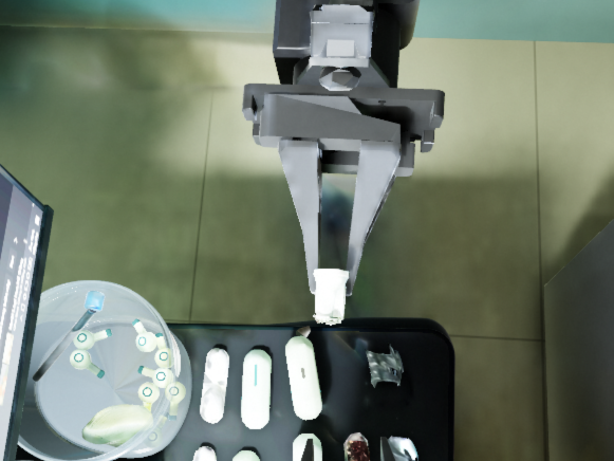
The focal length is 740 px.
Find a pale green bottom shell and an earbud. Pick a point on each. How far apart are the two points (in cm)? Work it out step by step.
Pale green bottom shell: at (303, 407), depth ≈ 52.6 cm
Earbud: at (88, 337), depth ≈ 55.9 cm
Offset in the image plane ≈ 16.9 cm
Depth offset = 55.9 − 52.6 = 3.3 cm
Total distance = √(offset in the image plane² + depth offset²) = √(16.9² + 3.3²) = 17.2 cm
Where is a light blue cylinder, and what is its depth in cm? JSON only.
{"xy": [91, 303], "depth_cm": 50.1}
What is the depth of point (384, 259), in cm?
86.3
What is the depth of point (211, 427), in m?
0.55
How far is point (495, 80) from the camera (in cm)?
91.7
